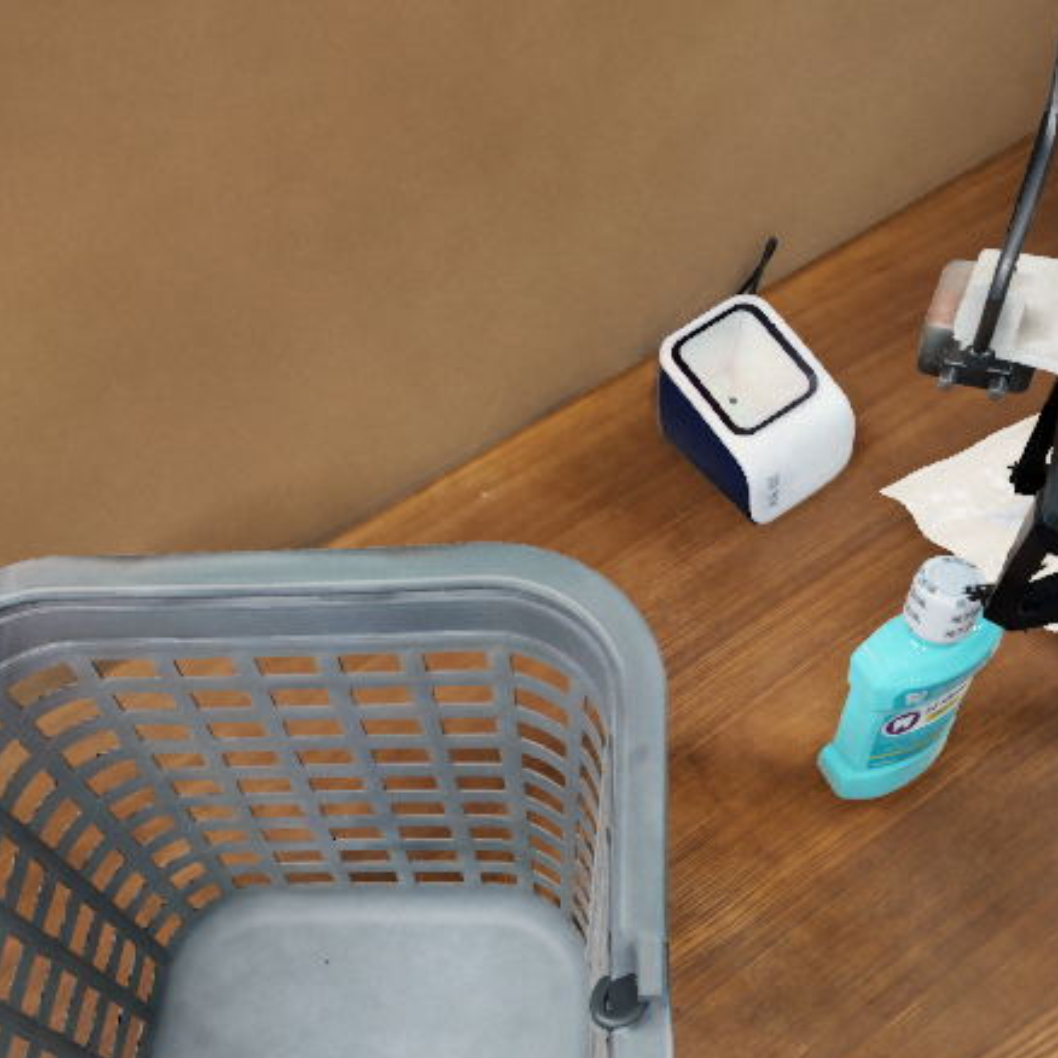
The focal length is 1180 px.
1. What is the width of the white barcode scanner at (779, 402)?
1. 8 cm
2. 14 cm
2. 14 cm
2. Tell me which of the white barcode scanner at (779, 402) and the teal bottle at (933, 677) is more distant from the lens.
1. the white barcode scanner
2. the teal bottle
1. the white barcode scanner
